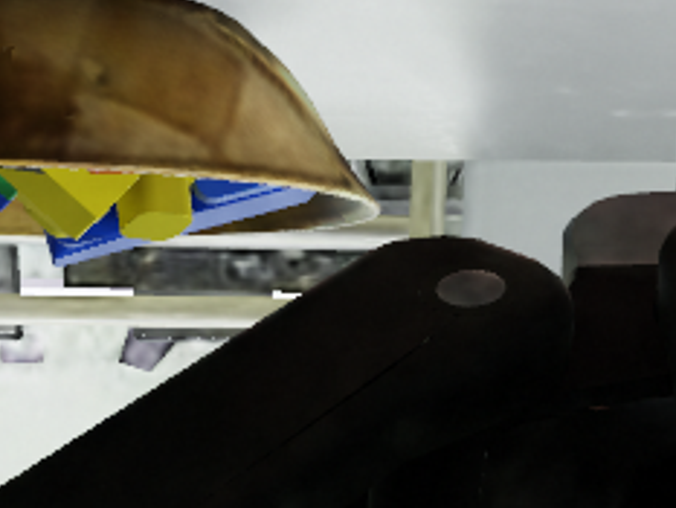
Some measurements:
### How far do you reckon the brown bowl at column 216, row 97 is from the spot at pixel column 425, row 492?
75.4 cm

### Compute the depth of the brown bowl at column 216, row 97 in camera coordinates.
87.2 cm

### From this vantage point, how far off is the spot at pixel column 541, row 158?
144.9 cm

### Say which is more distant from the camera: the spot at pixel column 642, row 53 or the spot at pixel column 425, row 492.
the spot at pixel column 642, row 53

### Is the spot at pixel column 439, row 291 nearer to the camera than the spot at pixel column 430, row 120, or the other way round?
the spot at pixel column 439, row 291

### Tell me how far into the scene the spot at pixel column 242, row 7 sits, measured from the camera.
94.9 cm

